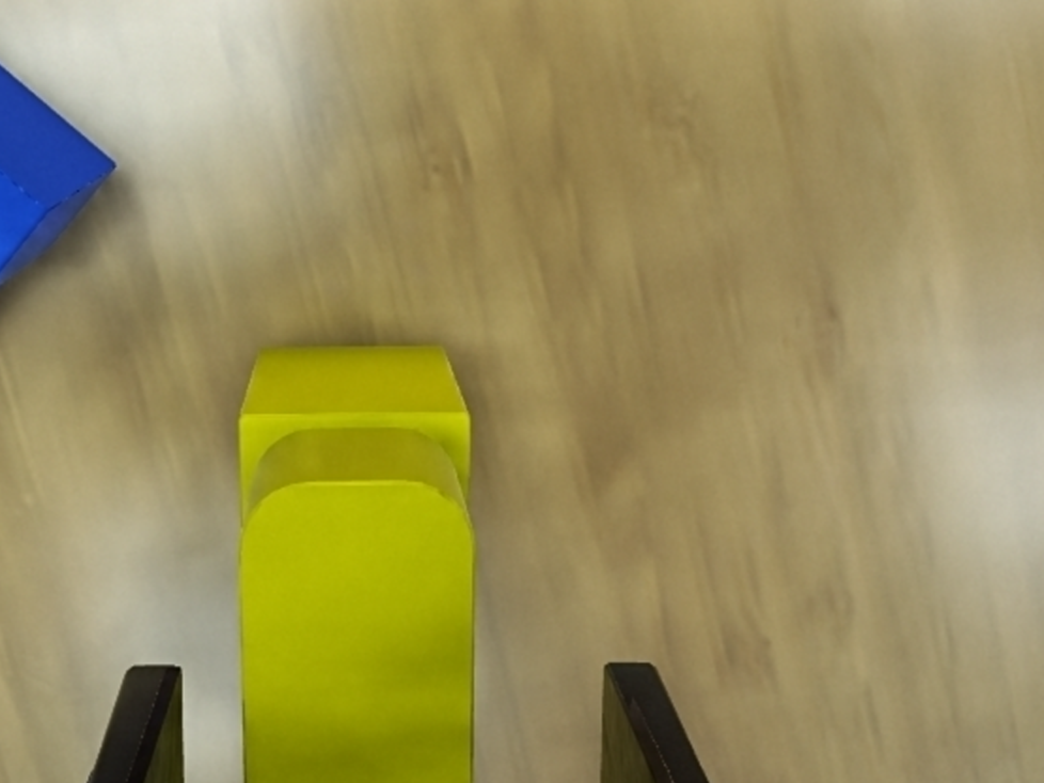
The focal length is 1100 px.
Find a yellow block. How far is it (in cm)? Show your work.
Position in the image: (345, 723)
Opposite edges: (240, 657), (473, 657)
Apparent size = 473 - 240 = 233 px
True size ≈ 2.8 cm
Depth = focal length * true size / apparent size = 1100 * 2.8 / 233 = 13.2 cm
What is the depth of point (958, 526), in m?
0.194
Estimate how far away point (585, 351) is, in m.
0.187
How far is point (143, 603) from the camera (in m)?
0.192
